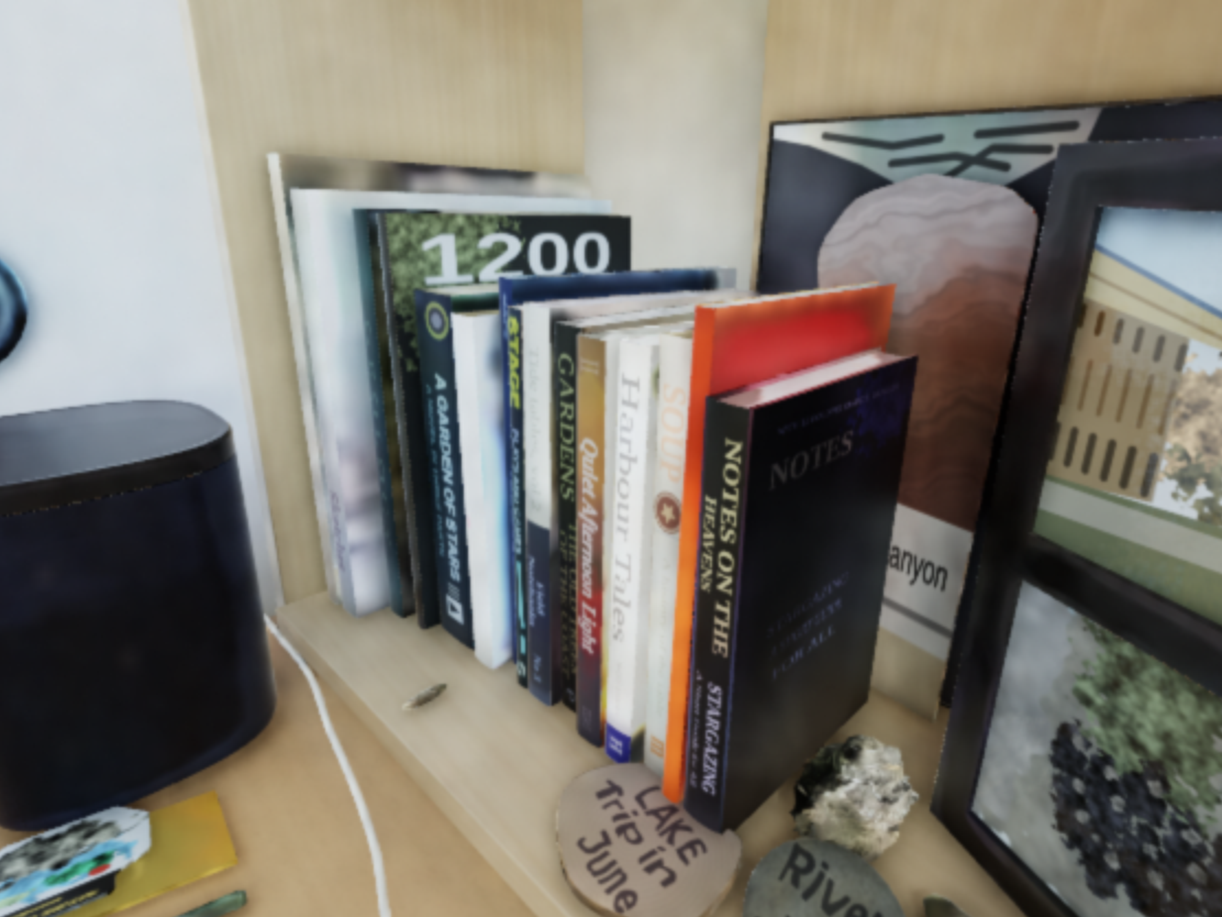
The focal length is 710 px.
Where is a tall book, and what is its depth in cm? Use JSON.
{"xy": [324, 253], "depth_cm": 38.3}
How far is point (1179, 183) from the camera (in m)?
0.20
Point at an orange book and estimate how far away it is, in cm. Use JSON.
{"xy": [732, 328], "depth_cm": 25.5}
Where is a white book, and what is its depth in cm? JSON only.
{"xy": [478, 440], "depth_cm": 36.3}
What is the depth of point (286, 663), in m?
0.43
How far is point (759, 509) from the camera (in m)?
0.26
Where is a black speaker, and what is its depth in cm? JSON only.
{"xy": [23, 566], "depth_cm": 27.9}
